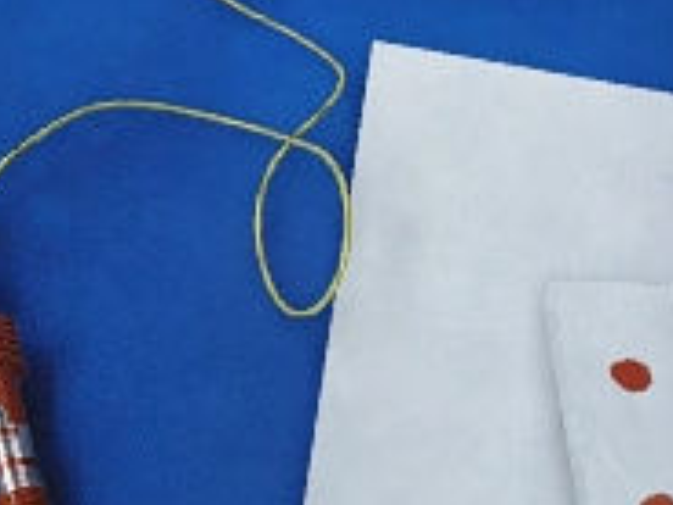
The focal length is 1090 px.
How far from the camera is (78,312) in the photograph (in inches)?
17.86

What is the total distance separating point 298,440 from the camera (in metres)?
0.421

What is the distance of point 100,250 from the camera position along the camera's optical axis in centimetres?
47.5

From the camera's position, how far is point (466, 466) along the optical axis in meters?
0.400

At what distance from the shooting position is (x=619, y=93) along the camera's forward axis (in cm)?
54.6

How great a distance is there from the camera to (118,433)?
1.374 ft

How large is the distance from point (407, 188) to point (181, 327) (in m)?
0.117

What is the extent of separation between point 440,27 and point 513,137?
0.331 ft

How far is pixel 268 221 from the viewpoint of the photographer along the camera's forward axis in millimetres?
493

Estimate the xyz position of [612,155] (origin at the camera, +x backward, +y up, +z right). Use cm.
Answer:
(-51.6, 4.7, 13.2)

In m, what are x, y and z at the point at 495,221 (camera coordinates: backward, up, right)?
(-0.482, 0.014, 0.071)

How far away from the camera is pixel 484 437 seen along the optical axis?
40.9 cm

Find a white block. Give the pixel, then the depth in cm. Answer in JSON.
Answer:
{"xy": [649, 419], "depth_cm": 40.0}
